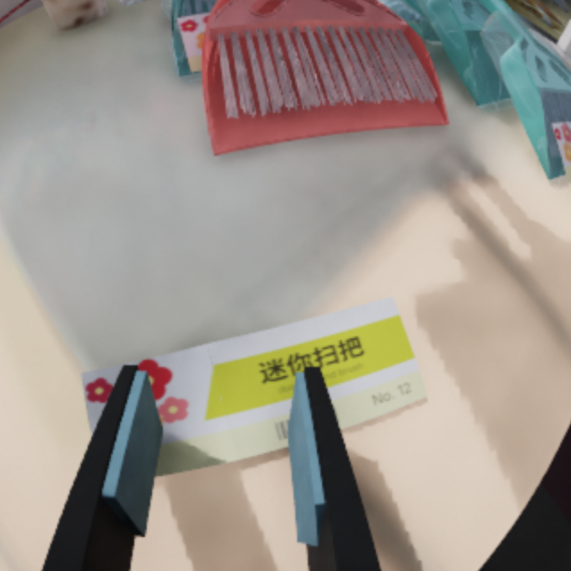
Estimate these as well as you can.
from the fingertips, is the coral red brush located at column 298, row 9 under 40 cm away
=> Yes
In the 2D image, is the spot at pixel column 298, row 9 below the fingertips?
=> No
